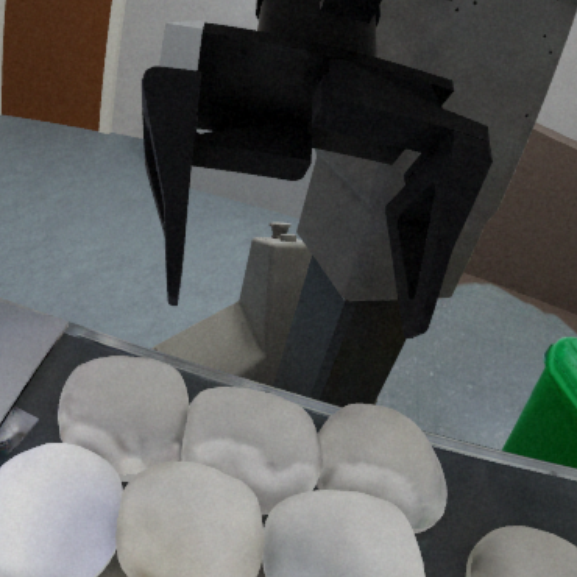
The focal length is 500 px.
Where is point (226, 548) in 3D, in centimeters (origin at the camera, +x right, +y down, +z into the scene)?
(-3.1, 13.1, 22.6)

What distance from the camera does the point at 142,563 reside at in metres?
0.212

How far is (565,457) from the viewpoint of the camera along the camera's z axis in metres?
0.966

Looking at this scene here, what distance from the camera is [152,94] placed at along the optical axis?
0.154 meters

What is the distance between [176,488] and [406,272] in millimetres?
164

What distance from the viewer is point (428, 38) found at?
386 mm

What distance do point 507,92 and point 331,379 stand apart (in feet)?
1.365

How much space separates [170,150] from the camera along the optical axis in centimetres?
15.7

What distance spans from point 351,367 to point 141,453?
41.9 cm

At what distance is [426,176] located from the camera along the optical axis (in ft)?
0.652

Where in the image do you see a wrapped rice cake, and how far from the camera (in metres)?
(187, 540), 0.223 metres

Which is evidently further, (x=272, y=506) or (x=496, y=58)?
(x=496, y=58)

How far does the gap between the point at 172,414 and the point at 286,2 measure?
0.235m

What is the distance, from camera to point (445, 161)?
0.602 ft

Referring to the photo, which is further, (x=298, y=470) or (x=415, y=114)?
(x=298, y=470)

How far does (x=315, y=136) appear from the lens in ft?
0.753

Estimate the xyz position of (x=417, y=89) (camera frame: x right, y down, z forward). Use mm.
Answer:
(51, -80, 185)

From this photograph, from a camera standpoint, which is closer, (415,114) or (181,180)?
(181,180)
